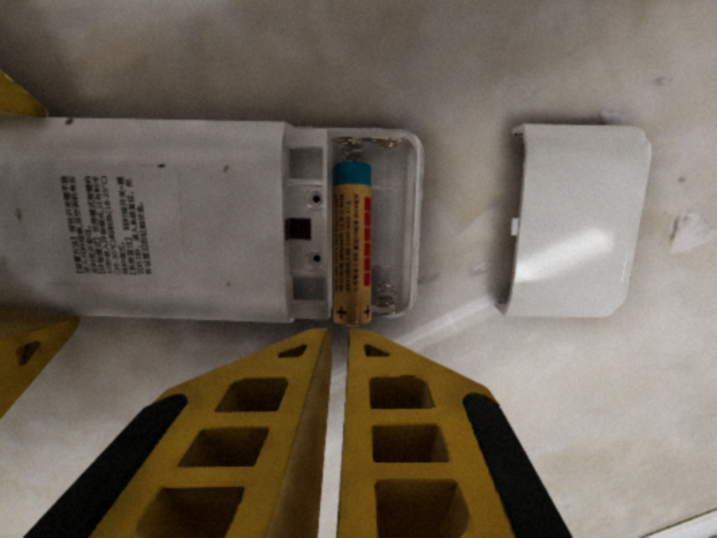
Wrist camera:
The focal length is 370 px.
Looking through the camera, the white remote control near (141,223) is about 9.7cm away.
The vector from the white remote control near (141,223) to the spot at (158,125) has a length of 2.5cm.
Measured from the camera, the farther of the spot at (378,119) and the spot at (63,406) is the spot at (63,406).
The range from the camera to the spot at (540,198) is 9.6cm.
The spot at (587,299) appears at a camera distance of 10.2cm.
Relative to the camera, the spot at (51,57) sits at a depth of 10.8cm.
The camera sees the spot at (158,125) at a depth of 9.5cm.
The camera is separated from the spot at (628,258) by 9.9cm.
